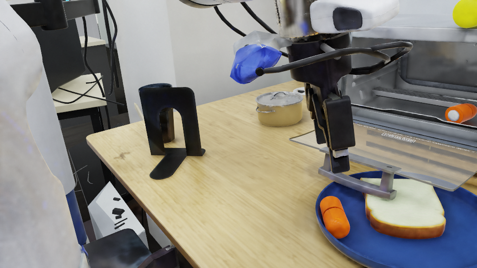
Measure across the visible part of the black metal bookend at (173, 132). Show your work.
True span ≈ 16.4 cm
Edge pixels: (168, 87), (178, 167)
Span in the image = √((178 - 168)² + (167 - 87)²) = 81 px
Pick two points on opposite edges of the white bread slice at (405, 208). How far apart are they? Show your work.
True span ≈ 10.6 cm
Edge pixels: (365, 208), (443, 208)
Span in the image = 443 - 365 = 78 px
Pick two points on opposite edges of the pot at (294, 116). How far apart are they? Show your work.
True span ≈ 11.3 cm
Edge pixels: (257, 115), (302, 111)
Span in the image = √((302 - 257)² + (115 - 111)²) = 45 px
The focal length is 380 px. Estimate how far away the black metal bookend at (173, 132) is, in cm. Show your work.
Depth = focal length · true span / span in the image = 380 · 16.4 / 81 = 76.9 cm
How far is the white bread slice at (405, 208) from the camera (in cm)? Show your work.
Depth = focal length · true span / span in the image = 380 · 10.6 / 78 = 51.6 cm
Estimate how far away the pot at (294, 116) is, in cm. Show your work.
Depth = focal length · true span / span in the image = 380 · 11.3 / 45 = 95.4 cm
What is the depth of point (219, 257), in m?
0.512
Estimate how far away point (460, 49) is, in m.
0.787
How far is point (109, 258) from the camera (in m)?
0.673
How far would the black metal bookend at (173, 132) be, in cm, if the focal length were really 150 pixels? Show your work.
Depth = focal length · true span / span in the image = 150 · 16.4 / 81 = 30.4 cm
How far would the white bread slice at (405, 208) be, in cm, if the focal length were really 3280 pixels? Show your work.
Depth = focal length · true span / span in the image = 3280 · 10.6 / 78 = 445.7 cm
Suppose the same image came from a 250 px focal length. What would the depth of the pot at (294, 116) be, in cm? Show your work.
Depth = focal length · true span / span in the image = 250 · 11.3 / 45 = 62.8 cm
